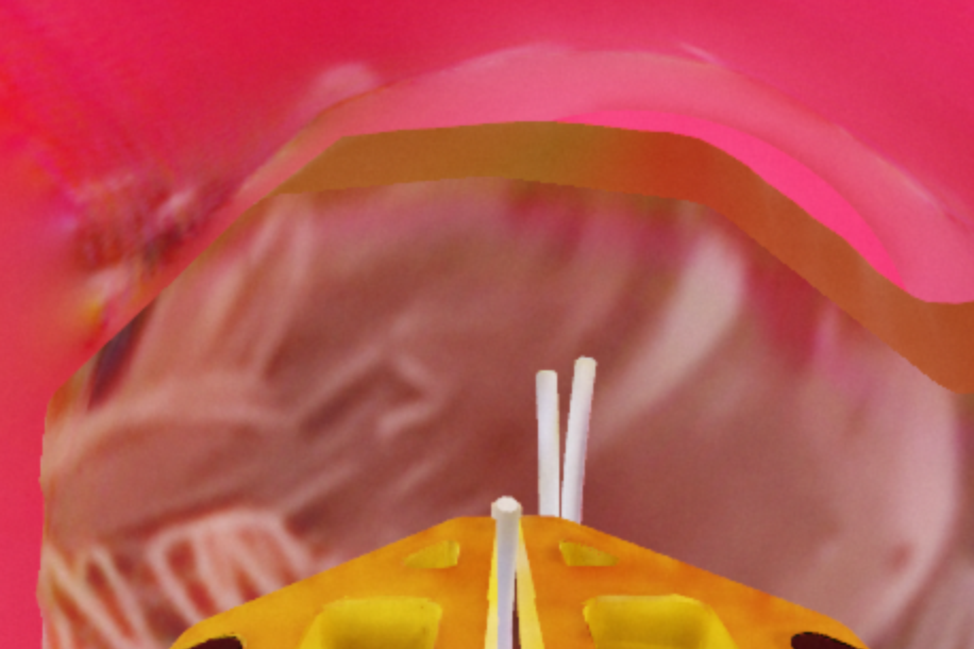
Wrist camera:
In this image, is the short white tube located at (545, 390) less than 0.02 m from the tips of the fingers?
No.

